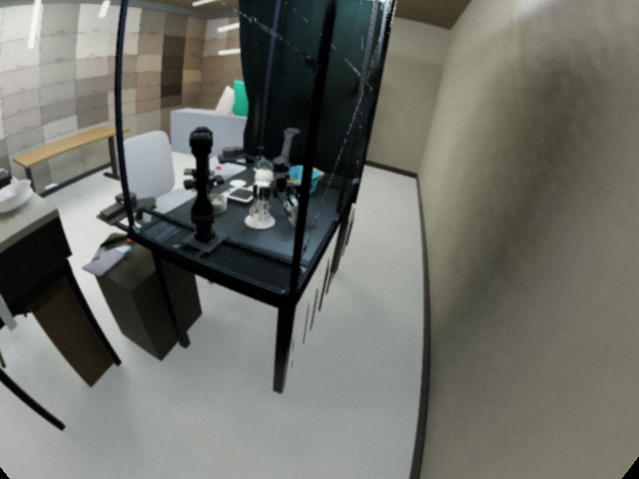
Which is closer: point x=463, y=270, the white bowl at pixel x=13, y=199? the white bowl at pixel x=13, y=199
What distance is point x=446, y=343 from the camera at? 1318 millimeters
Camera distance of point x=520, y=405? 540 millimeters
Identify the one closer to the camera: point x=551, y=322 or point x=512, y=272. point x=551, y=322
Find the depth of point x=238, y=264. 968 millimeters
